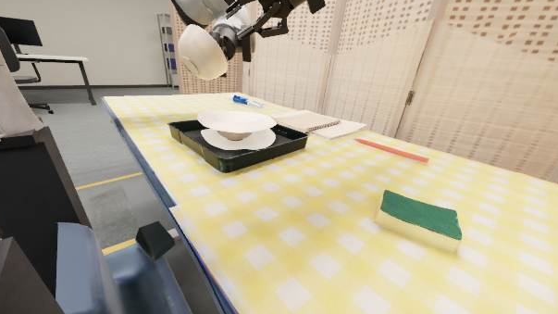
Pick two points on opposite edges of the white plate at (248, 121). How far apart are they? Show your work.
Actual span ≈ 19.0 cm
Opposite edges: (199, 122), (275, 122)
Span in the image = 275 - 199 = 76 px
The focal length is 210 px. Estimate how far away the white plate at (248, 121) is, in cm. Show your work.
Distance from the camera = focal length * actual span / span in the image = 210 * 19.0 / 76 = 52.5 cm
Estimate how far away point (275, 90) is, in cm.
127.3
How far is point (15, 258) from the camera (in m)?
0.23
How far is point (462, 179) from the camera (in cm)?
46.5
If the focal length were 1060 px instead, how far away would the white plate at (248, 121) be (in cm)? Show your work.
Distance from the camera = focal length * actual span / span in the image = 1060 * 19.0 / 76 = 265.0 cm
